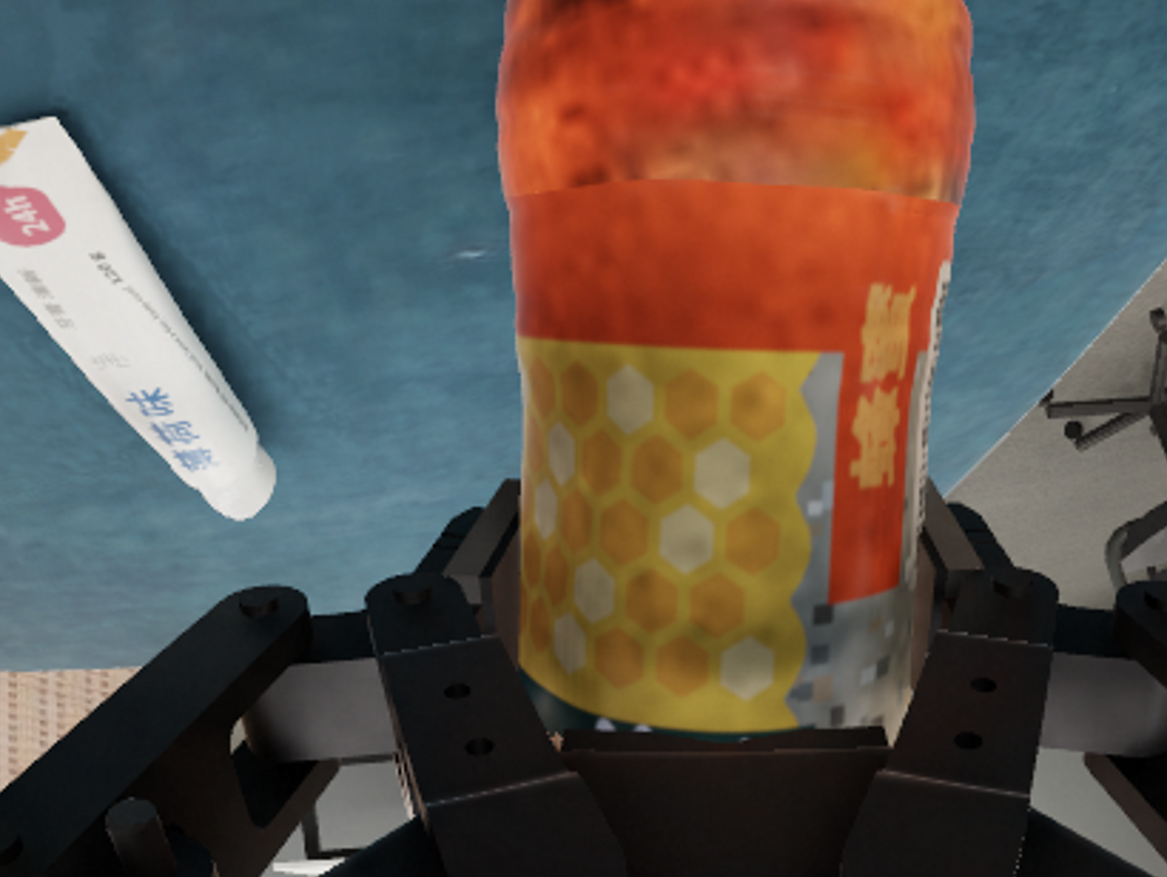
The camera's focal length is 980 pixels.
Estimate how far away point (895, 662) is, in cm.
12.4
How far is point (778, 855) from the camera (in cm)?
7.1
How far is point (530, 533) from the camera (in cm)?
12.8
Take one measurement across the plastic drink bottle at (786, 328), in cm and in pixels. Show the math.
True size ~ 5.5 cm
Endpoints: (515, 331), (941, 327)
Apparent size = sqrt((941 - 515)**2 + (331 - 327)**2) = 426 px
